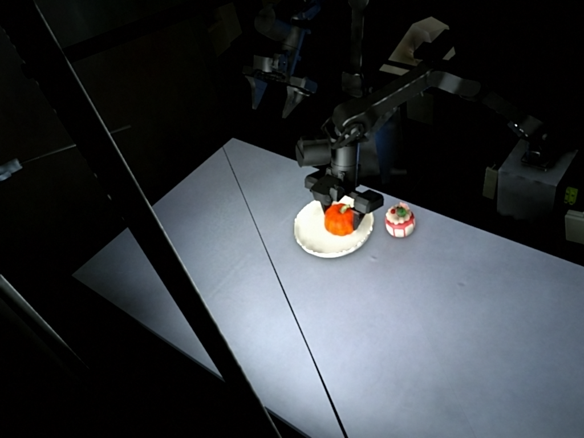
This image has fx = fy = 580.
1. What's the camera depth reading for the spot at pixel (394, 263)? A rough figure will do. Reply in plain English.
I'd say 1.3 m.
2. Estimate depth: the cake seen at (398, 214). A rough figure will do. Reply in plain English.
Roughly 1.3 m.
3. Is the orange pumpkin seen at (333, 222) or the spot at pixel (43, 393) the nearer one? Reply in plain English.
The spot at pixel (43, 393) is the nearer one.
